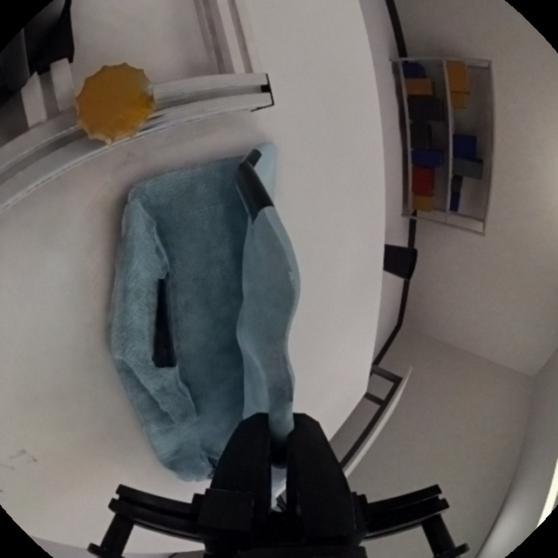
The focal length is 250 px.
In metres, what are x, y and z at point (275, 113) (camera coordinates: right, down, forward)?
(-0.002, -0.110, 0.139)

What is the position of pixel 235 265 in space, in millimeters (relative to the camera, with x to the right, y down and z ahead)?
(-26, -8, 149)

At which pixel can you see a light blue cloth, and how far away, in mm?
[205, 282], 137 mm

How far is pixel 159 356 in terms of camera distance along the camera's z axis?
0.11m

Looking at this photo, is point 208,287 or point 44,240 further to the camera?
point 208,287

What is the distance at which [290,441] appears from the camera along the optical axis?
0.218 ft

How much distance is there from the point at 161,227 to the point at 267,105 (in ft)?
0.29

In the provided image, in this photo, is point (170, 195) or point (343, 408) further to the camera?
point (343, 408)

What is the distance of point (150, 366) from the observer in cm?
11.0

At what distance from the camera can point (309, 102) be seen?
15.6 centimetres

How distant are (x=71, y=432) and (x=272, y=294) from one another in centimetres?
15.0

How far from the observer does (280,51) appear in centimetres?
12.0

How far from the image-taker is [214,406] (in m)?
0.17

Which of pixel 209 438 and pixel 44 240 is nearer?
pixel 44 240

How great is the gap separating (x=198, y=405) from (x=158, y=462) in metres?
0.07

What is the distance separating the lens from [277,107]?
138 mm

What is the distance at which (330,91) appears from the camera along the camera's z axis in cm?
16.8

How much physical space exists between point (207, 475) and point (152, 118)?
242mm
